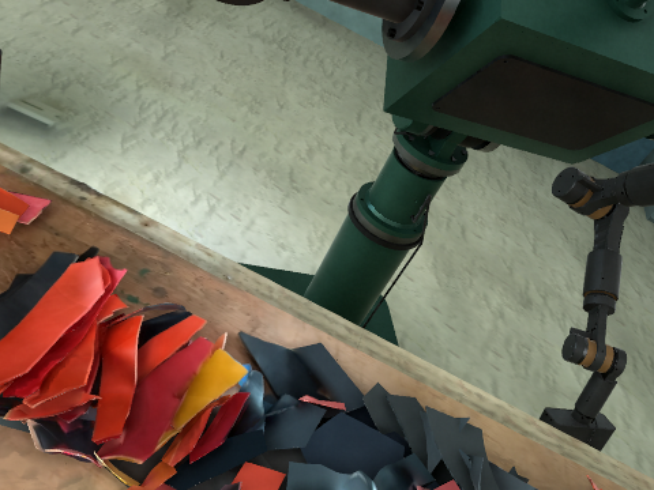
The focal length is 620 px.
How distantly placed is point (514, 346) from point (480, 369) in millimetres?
208

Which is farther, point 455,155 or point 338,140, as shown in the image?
point 338,140

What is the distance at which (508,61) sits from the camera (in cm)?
64.4

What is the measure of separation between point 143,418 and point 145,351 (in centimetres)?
7.3

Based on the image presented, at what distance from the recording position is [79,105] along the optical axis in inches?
81.48

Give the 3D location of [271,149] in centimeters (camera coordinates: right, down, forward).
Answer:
(-20.7, -36.0, 231.5)

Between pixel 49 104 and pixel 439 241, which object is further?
pixel 439 241

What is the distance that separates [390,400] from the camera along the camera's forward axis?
655 mm

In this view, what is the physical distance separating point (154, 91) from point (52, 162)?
0.59 metres

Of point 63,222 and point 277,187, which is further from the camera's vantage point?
point 277,187

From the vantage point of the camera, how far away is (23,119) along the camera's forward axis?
1.92 m

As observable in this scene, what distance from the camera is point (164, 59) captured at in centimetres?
247.7

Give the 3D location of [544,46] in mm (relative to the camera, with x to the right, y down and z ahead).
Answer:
(218, -199, 618)

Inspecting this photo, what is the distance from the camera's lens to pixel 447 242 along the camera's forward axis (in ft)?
7.59

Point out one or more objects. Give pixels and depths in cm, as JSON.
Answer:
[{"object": "orange strip", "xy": [0, 221], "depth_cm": 64.7}, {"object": "dark grey scrap", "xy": [322, 376], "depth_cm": 68.0}, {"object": "yellow offcut", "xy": [222, 376], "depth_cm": 60.0}, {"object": "red offcut", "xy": [123, 385], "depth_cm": 55.0}]

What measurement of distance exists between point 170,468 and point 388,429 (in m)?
0.23

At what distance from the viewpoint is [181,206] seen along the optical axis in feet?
6.27

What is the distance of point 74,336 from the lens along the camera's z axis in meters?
0.57
